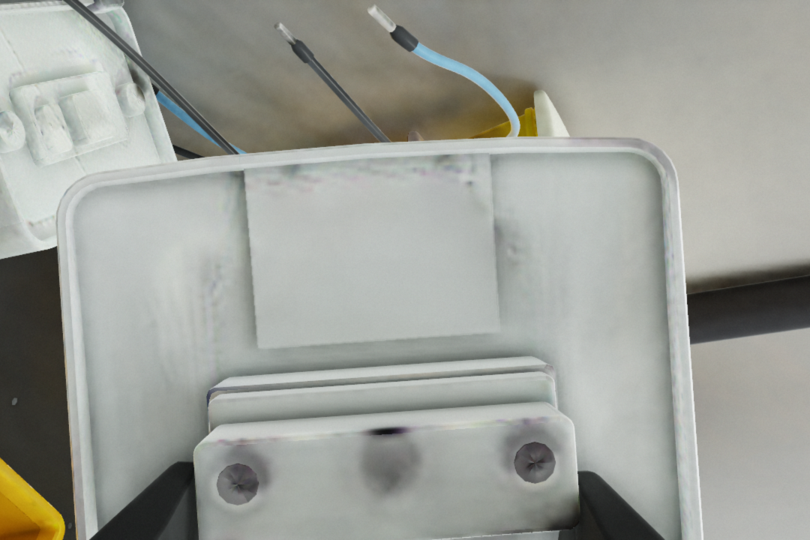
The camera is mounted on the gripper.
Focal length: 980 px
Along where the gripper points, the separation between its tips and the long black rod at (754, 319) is 34.5cm.
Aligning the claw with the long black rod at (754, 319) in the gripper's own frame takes 18.8cm to the right and 20.0cm down.
